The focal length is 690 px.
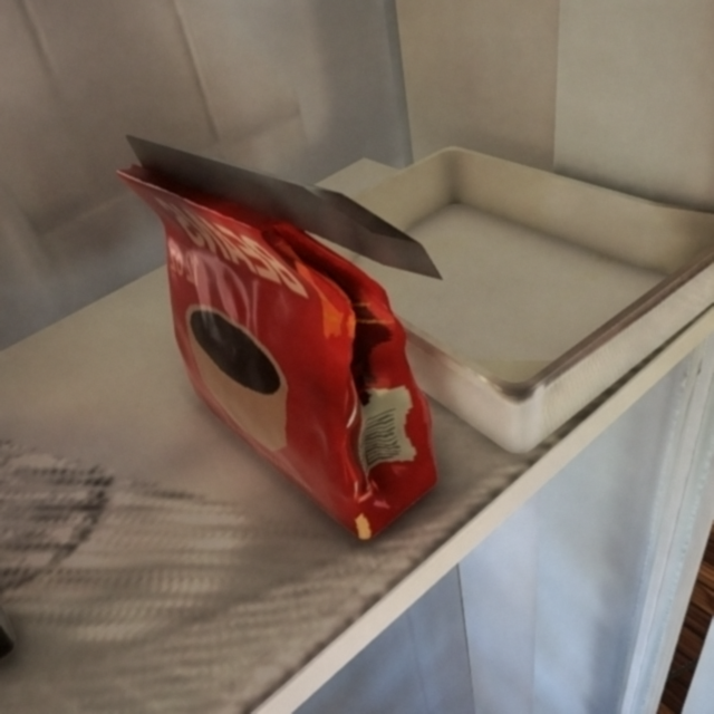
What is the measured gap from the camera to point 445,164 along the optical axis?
1.502 feet

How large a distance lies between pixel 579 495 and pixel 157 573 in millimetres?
384

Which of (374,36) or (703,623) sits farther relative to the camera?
(703,623)

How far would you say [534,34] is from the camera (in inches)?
15.79

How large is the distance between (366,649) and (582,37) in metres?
0.762

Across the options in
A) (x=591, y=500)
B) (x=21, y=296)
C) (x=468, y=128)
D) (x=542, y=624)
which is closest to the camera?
(x=21, y=296)

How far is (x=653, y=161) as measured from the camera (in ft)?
1.182

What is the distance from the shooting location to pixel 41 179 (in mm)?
405

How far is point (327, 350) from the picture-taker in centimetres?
23.3

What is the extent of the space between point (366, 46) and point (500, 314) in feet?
0.848

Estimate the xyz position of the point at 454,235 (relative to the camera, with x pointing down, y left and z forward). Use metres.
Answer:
(-0.078, -0.063, 0.443)

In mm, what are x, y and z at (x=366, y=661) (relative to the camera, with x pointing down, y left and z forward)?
(394, -12, 897)

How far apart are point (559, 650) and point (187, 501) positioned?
57.1 cm

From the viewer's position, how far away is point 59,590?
0.938 feet

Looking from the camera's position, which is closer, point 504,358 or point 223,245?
point 223,245

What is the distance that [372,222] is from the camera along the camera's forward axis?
18.6 cm

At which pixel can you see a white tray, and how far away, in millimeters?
[553, 394], 291 millimeters

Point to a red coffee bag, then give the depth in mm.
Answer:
(244, 288), 265 mm

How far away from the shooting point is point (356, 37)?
19.86 inches
